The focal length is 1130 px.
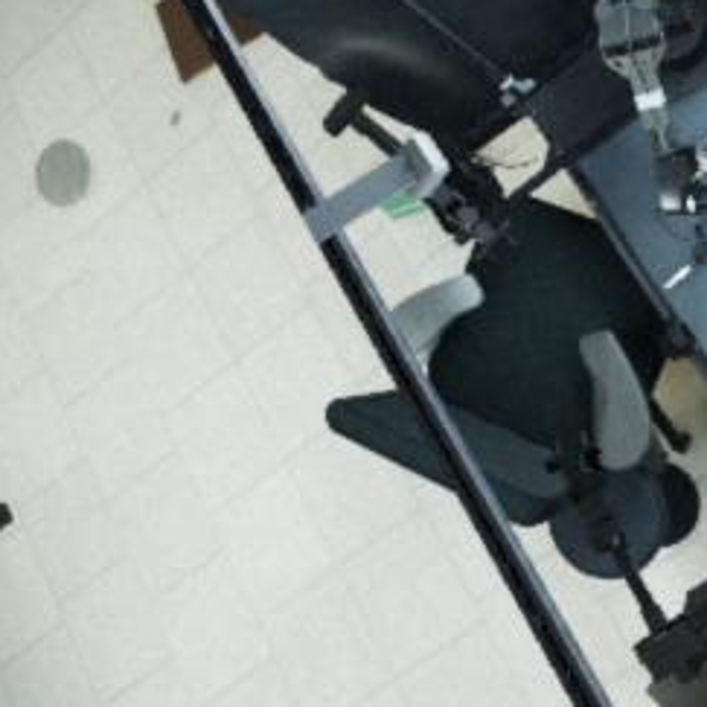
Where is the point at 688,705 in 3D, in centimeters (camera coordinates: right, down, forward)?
(67.9, 71.4, 227.5)

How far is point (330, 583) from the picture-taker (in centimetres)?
328.7

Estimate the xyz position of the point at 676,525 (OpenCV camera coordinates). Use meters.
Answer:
(0.808, 0.432, 2.783)

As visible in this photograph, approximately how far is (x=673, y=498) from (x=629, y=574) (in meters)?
1.093

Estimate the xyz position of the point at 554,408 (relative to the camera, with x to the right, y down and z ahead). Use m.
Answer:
(0.433, 0.120, 2.413)

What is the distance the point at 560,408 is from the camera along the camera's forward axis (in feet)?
7.895

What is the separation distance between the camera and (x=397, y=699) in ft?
10.367

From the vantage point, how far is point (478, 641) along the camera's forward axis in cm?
305.1

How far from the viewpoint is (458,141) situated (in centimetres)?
229.8

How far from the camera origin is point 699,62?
203.8 cm

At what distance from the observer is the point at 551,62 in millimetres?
2231

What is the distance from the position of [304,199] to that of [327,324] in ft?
7.803

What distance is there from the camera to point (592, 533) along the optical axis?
71.74 inches

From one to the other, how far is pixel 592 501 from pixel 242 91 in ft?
3.455

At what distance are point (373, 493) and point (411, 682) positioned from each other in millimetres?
516

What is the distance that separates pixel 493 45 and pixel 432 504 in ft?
4.821

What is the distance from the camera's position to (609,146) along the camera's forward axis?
7.089 ft

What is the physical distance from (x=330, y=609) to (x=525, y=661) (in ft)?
1.959
